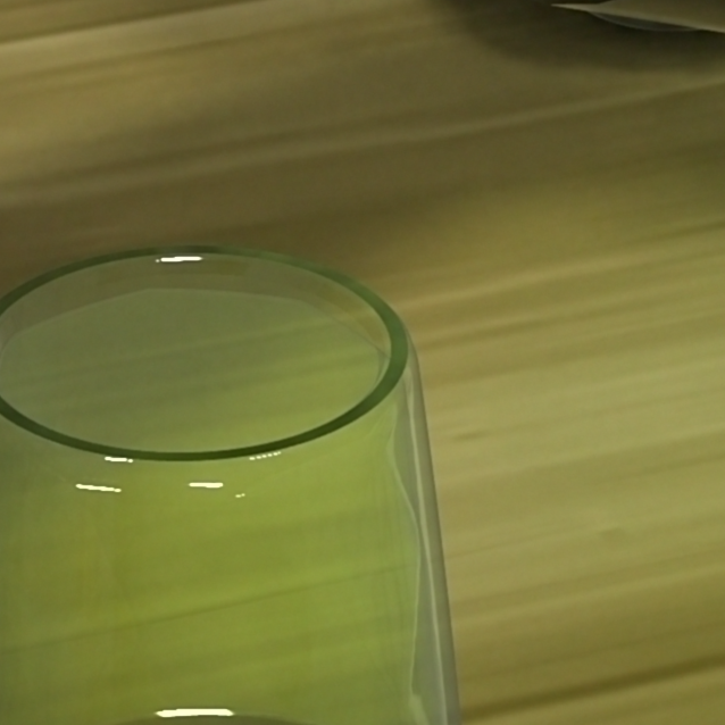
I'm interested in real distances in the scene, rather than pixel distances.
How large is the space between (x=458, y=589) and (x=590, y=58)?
0.583 feet

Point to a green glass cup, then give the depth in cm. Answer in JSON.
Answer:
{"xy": [160, 639], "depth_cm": 55.4}

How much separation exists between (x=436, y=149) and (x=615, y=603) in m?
0.146

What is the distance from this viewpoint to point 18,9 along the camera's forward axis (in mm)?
837

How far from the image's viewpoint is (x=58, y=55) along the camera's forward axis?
82.0 cm

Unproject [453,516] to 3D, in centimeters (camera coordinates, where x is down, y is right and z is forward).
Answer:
(2.3, 1.3, 68.3)

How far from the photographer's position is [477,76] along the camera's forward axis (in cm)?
81.2

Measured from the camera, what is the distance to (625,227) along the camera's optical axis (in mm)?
763

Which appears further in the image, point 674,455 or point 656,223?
point 656,223

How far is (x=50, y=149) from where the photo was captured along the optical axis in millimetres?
788

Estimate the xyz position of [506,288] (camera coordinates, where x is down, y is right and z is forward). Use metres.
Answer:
(-0.012, 0.023, 0.745)

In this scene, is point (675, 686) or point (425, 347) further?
point (425, 347)

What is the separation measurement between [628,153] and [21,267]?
0.355 feet

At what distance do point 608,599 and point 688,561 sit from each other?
0.016 meters

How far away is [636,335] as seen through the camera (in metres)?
0.731

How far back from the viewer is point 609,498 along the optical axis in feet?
2.256

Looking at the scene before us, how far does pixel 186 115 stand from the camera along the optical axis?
0.799 meters

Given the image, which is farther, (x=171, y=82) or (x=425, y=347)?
(x=171, y=82)
